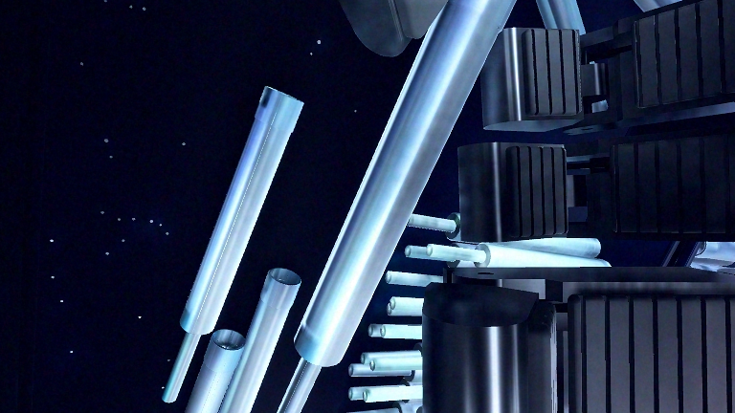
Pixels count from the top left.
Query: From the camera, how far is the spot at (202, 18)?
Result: 14.9 centimeters
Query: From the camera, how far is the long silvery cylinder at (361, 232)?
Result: 10.2 centimeters
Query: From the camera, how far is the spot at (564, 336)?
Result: 6.5 centimeters
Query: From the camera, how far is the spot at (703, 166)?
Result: 8.4 centimeters
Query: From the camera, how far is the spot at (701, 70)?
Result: 8.7 centimeters
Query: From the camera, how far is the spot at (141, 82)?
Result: 14.9 centimeters
